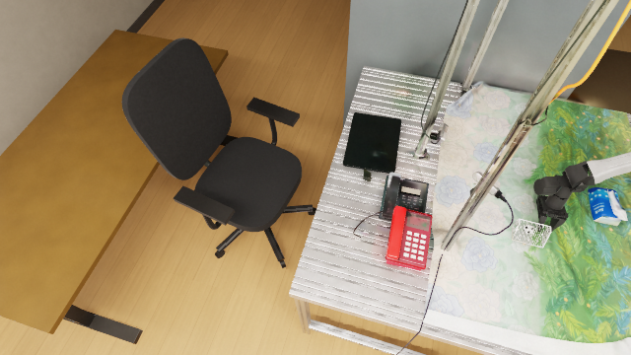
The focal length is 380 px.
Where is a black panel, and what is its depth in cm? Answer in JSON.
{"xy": [377, 151], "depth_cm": 161.9}
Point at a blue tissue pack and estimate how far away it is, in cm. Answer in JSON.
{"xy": [606, 209], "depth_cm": 140.8}
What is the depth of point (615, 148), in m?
1.611
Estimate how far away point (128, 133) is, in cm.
174.2
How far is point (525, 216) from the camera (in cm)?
145.0
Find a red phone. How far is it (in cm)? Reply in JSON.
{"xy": [395, 239], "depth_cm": 130.6}
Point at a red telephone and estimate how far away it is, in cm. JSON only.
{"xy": [411, 250], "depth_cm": 131.1}
